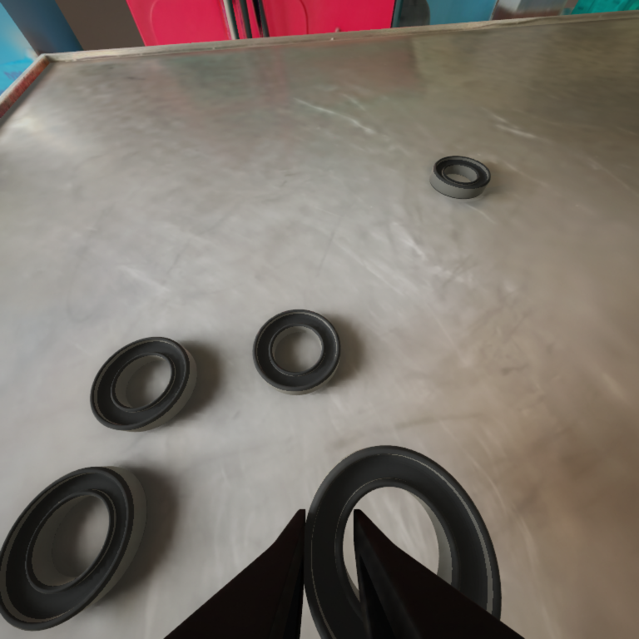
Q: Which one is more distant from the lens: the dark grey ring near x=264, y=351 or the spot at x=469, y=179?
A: The spot at x=469, y=179
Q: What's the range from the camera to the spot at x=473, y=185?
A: 0.31 meters
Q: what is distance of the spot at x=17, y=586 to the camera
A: 0.14 meters
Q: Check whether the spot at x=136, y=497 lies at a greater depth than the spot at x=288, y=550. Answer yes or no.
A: Yes
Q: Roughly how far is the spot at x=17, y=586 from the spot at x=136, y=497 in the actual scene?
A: 0.07 meters
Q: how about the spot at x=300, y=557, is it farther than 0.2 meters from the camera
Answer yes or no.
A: No
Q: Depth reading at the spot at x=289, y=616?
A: 0.08 meters
